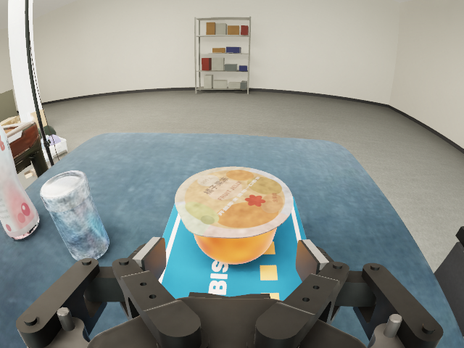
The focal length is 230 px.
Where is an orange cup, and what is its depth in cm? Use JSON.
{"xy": [238, 228], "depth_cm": 14.2}
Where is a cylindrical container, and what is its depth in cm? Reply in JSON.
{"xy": [72, 222], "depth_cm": 19.4}
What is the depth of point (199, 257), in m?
0.187
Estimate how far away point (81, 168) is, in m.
0.423
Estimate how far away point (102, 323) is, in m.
0.162
